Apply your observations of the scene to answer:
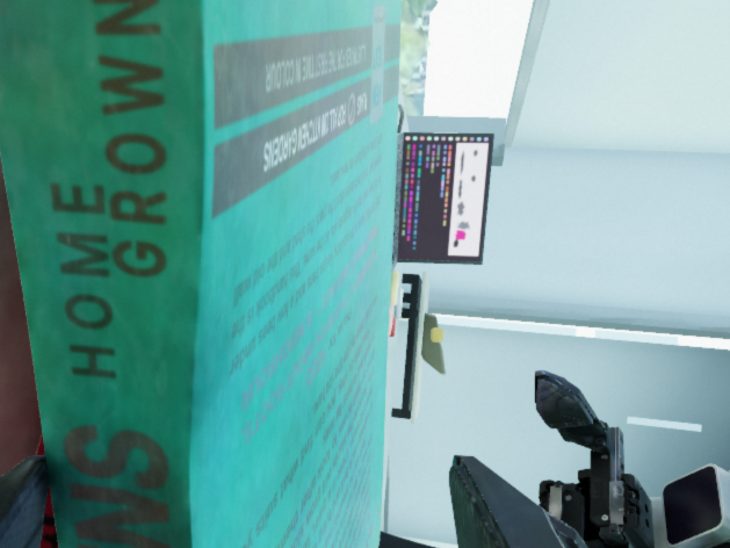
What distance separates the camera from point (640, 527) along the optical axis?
0.437 m

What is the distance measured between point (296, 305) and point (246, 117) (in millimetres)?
51

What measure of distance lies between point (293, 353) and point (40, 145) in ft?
0.228

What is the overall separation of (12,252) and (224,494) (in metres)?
0.066

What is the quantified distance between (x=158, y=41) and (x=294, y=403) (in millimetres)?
87

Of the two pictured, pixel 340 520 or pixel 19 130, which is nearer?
pixel 19 130

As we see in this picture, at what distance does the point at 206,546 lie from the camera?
115mm

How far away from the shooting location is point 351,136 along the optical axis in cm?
17.6

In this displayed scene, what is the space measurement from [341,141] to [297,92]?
0.040 meters

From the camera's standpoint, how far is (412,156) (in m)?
1.604

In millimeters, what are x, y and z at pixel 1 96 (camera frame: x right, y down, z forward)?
(-49, -24, 93)

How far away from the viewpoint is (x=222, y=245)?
0.334 ft

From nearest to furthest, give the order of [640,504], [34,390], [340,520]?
[34,390] → [340,520] → [640,504]

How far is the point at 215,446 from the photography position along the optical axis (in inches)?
4.46

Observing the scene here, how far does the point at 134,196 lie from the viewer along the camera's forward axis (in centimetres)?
9.5

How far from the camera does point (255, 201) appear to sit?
0.113m

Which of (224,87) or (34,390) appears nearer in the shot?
(224,87)

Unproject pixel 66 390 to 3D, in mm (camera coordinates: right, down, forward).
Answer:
(-46, 18, 107)

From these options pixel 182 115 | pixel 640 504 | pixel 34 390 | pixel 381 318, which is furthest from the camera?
pixel 640 504

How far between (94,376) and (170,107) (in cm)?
4.3

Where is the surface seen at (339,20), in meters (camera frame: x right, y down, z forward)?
(-0.006, -0.054, 0.153)

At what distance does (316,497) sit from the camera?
0.585 ft

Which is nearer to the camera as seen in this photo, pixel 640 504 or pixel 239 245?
pixel 239 245
